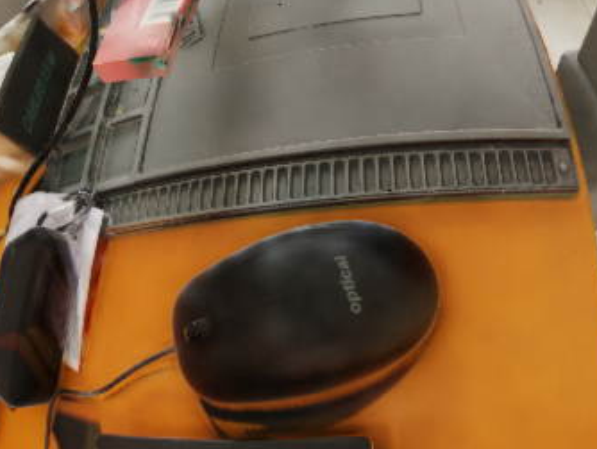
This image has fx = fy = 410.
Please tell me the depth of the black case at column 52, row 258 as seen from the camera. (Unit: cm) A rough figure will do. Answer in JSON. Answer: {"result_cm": 18}
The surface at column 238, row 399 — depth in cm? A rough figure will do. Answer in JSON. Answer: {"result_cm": 14}
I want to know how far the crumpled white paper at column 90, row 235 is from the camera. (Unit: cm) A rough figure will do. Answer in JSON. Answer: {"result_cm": 20}
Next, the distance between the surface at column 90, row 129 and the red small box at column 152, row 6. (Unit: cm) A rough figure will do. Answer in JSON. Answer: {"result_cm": 14}
